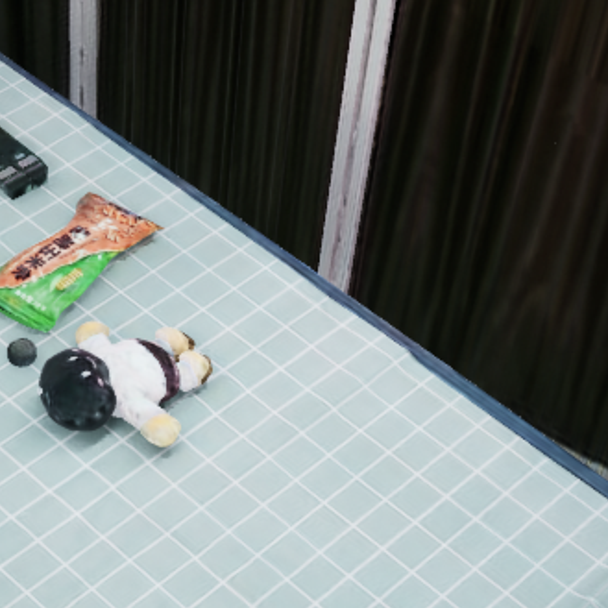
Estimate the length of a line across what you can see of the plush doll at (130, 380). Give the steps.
True span ≈ 15.7 cm
Opposite edges: (44, 364), (188, 391)
Apparent span = √((188 − 44)² + (391 − 364)²) = 147 px
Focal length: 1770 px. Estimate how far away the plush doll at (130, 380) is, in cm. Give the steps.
Distance = focal length × true span ÷ apparent span = 1770 × 15.7 ÷ 147 = 189.0 cm
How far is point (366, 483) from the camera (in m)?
1.779
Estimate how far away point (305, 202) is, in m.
2.509
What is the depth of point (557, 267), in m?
2.393
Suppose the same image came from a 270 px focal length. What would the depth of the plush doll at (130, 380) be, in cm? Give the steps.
Distance = focal length × true span ÷ apparent span = 270 × 15.7 ÷ 147 = 28.8 cm
